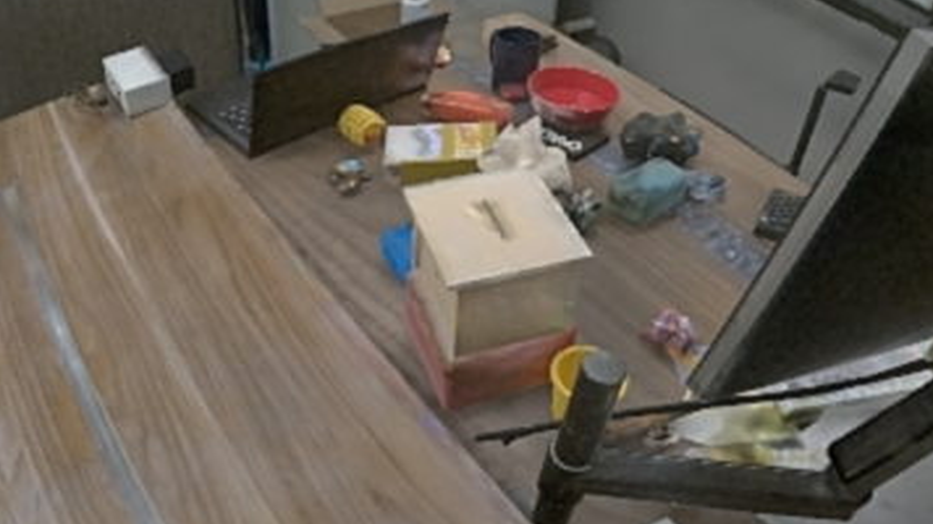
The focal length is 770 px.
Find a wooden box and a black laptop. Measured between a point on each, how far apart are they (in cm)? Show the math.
Wooden box: at (483, 279), depth: about 66.4 cm
Black laptop: at (381, 56), depth: about 109.0 cm
Gap across the image: about 41.1 cm
Depth gap = 109.0 - 66.4 = 42.6 cm
Distance = sqrt(gap across the image^2 + depth gap^2) = sqrt(41.1^2 + 42.6^2) = 59.2 cm
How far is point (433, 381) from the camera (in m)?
0.80
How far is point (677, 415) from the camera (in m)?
0.78
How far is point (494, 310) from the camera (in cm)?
70.8
